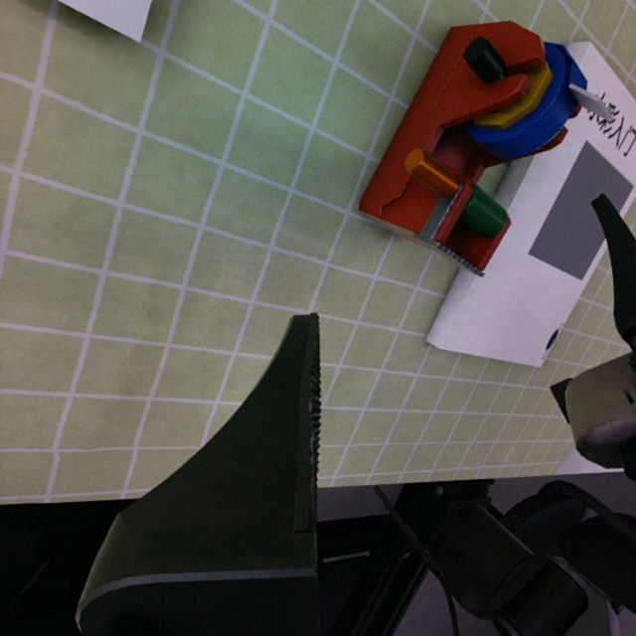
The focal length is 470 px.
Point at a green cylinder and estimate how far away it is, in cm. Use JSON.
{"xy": [475, 212], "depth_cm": 27.2}
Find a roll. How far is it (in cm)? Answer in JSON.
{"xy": [554, 115], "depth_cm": 26.1}
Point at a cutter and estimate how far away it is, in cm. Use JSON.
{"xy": [431, 224], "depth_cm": 27.2}
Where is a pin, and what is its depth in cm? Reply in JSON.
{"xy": [438, 183], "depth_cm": 25.5}
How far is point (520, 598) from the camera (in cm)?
47.3
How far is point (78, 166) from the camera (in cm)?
23.4
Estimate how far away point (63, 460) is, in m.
0.294
